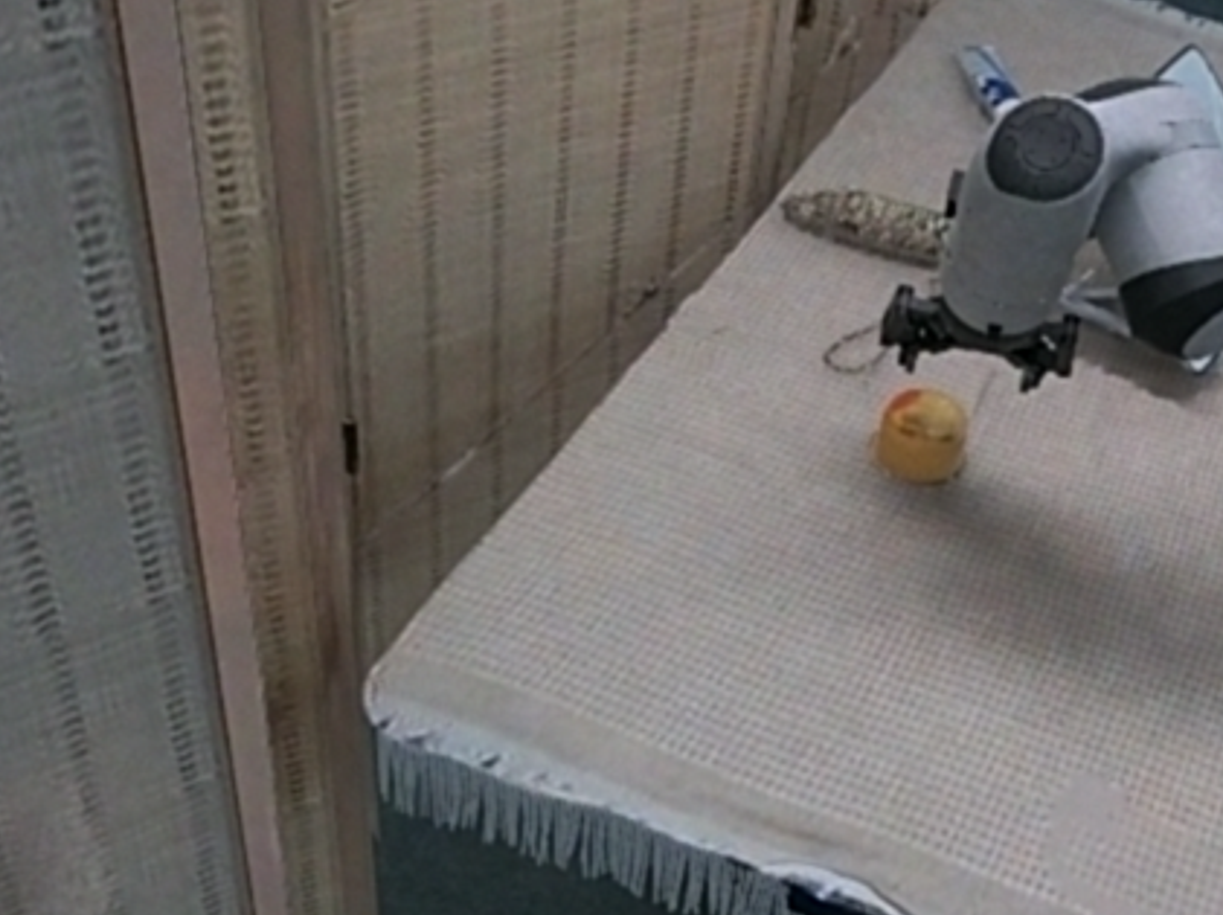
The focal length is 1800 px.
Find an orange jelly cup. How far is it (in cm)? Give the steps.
Location: (896, 445)
Edges: (868, 438), (966, 438)
Size in the image = 966 − 868 = 98 px
Real size ≈ 8.3 cm
Depth = focal length × real size / size in the image = 1800 × 8.3 / 98 = 152.4 cm
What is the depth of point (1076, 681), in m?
1.338
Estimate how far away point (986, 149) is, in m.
1.110
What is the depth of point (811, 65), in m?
2.346
